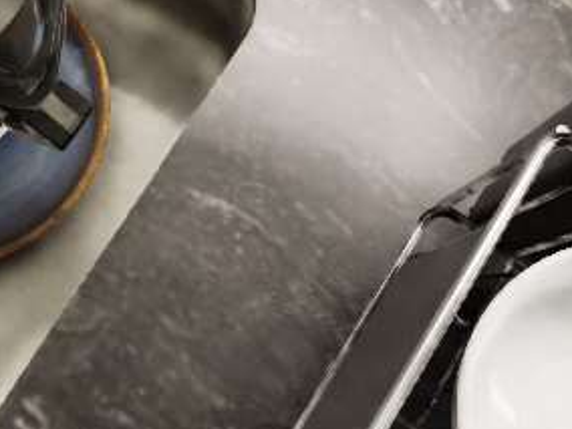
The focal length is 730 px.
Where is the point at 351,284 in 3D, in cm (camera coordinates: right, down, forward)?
(3.4, 3.8, 38.6)

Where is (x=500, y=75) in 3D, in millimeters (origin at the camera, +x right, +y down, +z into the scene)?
(120, -78, 427)

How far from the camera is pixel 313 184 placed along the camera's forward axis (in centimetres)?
39.4

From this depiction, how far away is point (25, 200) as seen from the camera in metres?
0.485

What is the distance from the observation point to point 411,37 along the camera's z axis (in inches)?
16.64

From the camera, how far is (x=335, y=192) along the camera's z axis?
15.57 inches

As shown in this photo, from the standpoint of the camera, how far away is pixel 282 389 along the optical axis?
0.368 meters

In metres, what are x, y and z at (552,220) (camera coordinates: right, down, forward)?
(0.103, 0.003, 0.292)

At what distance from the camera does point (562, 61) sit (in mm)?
435

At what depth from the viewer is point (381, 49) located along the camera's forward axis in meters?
0.418

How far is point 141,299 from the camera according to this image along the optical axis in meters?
0.366

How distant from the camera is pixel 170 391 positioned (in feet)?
1.176
